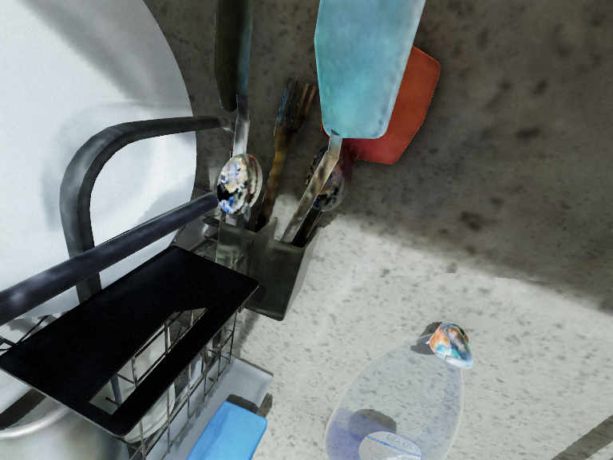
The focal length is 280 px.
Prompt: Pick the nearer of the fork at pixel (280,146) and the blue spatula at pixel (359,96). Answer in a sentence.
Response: Between the fork at pixel (280,146) and the blue spatula at pixel (359,96), the one closer to the camera is the blue spatula.

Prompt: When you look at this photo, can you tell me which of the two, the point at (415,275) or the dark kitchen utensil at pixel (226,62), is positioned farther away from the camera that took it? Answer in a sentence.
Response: Looking at the point at (415,275) and the dark kitchen utensil at pixel (226,62), the one further back is the point at (415,275).

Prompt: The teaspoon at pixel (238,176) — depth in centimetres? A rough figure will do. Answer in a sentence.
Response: The depth at the teaspoon at pixel (238,176) is 22 cm.

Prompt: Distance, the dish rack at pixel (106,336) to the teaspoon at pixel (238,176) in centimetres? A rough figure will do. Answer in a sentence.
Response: The real-world distance between the dish rack at pixel (106,336) and the teaspoon at pixel (238,176) is approximately 13 cm.

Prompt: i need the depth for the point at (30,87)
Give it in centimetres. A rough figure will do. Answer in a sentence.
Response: The estimated depth of the point at (30,87) from the camera is 16 cm.

